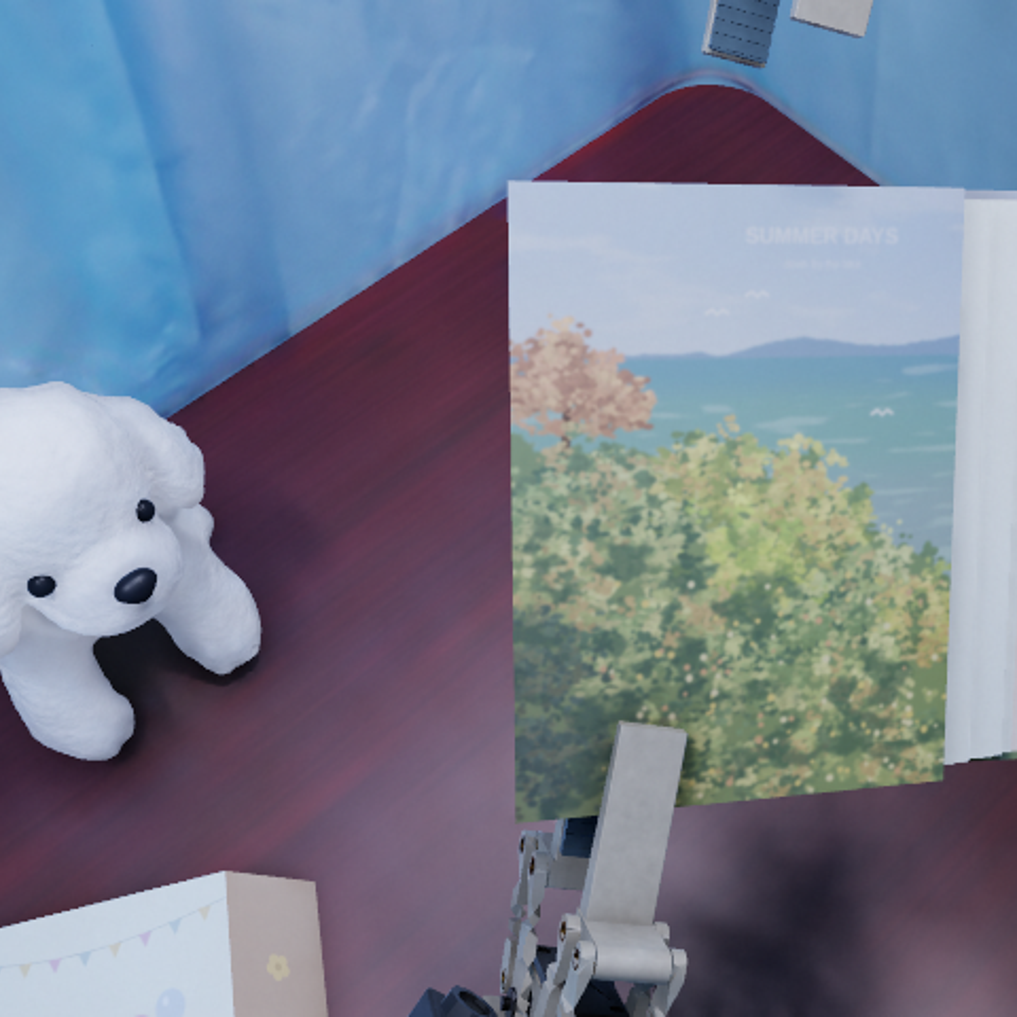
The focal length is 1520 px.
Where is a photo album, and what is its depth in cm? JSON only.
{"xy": [804, 547], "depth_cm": 45.3}
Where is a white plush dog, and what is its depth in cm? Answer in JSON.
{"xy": [130, 520], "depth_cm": 63.6}
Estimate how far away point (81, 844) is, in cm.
72.0
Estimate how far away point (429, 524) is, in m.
0.820
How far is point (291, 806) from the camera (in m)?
0.732
